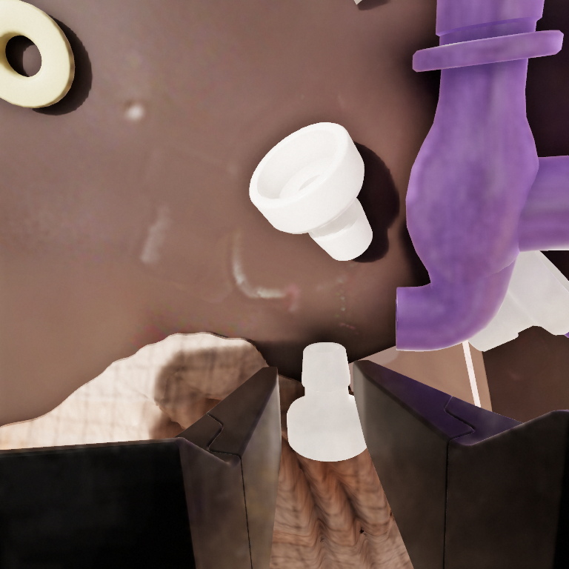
Operator: How much left-right adjustment before the fingers are lined up with pixel column 286, row 372?
Robot: 0.8 centimeters left, roughly.
Operator: In which lateral direction, left or right, does pixel column 176, row 334 sit relative to the gripper?
Robot: Confirmed: left.
Operator: Compute the x-y correction (gripper frame, no approach) needed to point the gripper at pixel column 392, row 177.
Robot: 1.9 centimeters right and 5.4 centimeters up should do it.
Operator: Along the approach direction, how far must the gripper still advance to reach pixel column 392, row 177?
Robot: I'd say 0.7 centimeters.
Operator: Would moving the gripper 3 centimeters in its pointing direction leave it still before pixel column 286, row 372? (yes/no)
Robot: no
Operator: What's the depth to pixel column 176, row 334?
Robot: About 11.5 centimeters from the camera.
